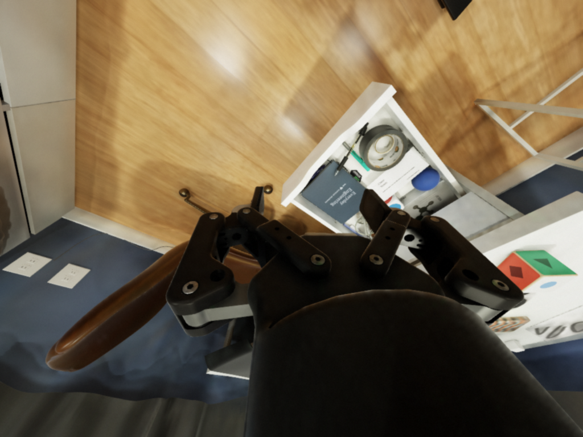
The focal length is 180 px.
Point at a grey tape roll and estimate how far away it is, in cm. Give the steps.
Location: (395, 159)
Edges: (367, 132), (398, 163)
Apparent size = √((398 − 367)² + (163 − 132)²) = 44 px
True size ≈ 10.9 cm
Distance from the camera = focal length × true size / apparent size = 180 × 10.9 / 44 = 44.6 cm
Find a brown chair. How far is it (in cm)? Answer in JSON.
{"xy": [99, 335], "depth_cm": 60.6}
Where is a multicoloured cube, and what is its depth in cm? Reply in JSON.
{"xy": [524, 267], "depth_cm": 33.1}
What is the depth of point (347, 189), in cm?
52.3
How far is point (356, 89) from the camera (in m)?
0.81
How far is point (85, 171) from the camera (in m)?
1.07
